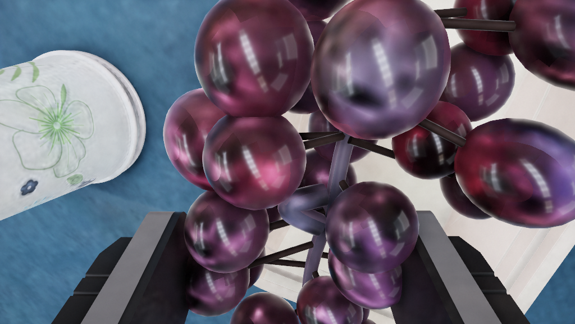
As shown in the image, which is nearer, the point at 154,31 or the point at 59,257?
the point at 154,31

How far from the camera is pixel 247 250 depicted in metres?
0.070

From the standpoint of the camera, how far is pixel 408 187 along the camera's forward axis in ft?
0.634

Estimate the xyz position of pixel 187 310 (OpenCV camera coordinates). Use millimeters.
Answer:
(-21, 31, 81)

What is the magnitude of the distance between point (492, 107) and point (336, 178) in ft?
0.109

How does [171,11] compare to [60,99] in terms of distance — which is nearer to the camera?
[60,99]

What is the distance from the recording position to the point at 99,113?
0.594ft

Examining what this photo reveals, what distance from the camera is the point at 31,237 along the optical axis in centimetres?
25.7

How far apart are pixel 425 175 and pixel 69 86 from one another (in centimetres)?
16.5

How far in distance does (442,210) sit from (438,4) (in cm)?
9.7

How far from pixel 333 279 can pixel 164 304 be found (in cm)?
3.3

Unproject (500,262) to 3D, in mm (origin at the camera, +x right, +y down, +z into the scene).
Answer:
(84, 40, 151)

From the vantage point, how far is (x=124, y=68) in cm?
20.3

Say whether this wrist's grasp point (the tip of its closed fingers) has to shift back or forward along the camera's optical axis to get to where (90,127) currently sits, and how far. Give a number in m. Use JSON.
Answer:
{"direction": "forward", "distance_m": 0.096}

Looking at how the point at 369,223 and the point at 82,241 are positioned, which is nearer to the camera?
the point at 369,223

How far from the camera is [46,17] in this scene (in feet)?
0.662

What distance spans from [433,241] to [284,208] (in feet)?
0.089

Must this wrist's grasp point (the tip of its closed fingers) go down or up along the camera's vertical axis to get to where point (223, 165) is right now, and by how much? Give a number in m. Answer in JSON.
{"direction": "up", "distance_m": 0.020}

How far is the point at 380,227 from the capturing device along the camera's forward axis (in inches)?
2.44

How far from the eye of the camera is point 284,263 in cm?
9.4

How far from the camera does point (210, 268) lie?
2.85 inches

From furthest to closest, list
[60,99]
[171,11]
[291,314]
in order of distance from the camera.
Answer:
[171,11], [60,99], [291,314]

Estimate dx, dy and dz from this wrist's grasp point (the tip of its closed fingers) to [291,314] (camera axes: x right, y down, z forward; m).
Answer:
(0.000, 0.016, 0.014)

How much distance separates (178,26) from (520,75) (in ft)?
0.521

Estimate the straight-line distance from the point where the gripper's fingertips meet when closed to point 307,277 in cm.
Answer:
1.6

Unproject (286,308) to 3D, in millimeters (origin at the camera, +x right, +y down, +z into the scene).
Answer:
(0, 35, 93)

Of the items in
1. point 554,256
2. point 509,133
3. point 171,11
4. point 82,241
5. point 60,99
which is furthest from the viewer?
point 82,241
